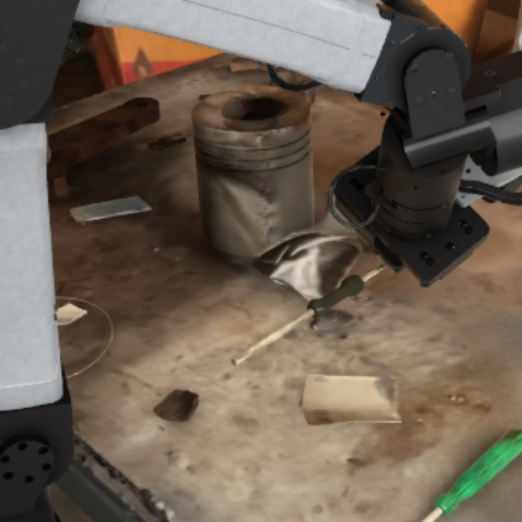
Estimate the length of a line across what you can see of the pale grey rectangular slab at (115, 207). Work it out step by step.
Real size ≈ 7.8 cm
Edge pixels: (70, 215), (145, 202)
Size in the image = sqrt((145 - 70)^2 + (215 - 202)^2) = 76 px
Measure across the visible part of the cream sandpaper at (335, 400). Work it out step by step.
Real size ≈ 8.2 cm
Edge pixels: (299, 400), (398, 400)
Size in the image = 398 - 299 = 99 px
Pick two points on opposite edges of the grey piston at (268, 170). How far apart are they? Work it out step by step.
Real size ≈ 11.2 cm
Edge pixels: (197, 173), (312, 169)
Size in the image = sqrt((312 - 197)^2 + (173 - 169)^2) = 115 px
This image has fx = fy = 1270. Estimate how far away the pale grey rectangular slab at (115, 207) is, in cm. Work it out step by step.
Depth = focal length * real size / size in the image = 1270 * 7.8 / 76 = 130.3 cm
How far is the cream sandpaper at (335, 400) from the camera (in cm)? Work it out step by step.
Depth = focal length * real size / size in the image = 1270 * 8.2 / 99 = 105.2 cm
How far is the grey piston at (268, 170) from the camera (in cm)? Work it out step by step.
Depth = focal length * real size / size in the image = 1270 * 11.2 / 115 = 123.7 cm
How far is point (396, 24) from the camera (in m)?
0.74
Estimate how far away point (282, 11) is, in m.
0.72
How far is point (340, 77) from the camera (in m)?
0.74
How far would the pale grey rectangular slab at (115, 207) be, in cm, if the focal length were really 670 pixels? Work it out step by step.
Depth = focal length * real size / size in the image = 670 * 7.8 / 76 = 68.8 cm
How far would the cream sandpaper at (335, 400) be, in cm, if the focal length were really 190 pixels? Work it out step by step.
Depth = focal length * real size / size in the image = 190 * 8.2 / 99 = 15.7 cm
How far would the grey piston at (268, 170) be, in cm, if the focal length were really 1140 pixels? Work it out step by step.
Depth = focal length * real size / size in the image = 1140 * 11.2 / 115 = 111.0 cm
